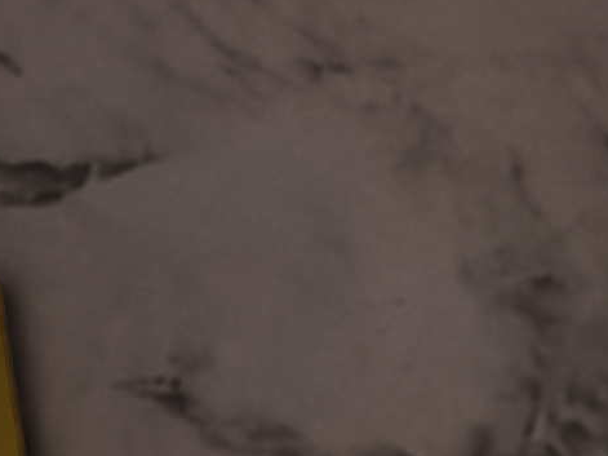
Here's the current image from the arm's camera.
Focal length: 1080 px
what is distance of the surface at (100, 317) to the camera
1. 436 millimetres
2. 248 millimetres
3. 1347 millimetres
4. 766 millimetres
2
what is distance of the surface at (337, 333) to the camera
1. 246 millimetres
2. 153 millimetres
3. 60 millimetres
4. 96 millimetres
1
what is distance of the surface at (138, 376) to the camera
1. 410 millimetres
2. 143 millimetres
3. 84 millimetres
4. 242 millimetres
4
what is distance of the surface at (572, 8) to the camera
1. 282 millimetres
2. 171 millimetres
1
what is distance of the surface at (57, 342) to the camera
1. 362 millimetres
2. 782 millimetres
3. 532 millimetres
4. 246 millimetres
4
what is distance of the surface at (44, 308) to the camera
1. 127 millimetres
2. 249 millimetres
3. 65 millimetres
2
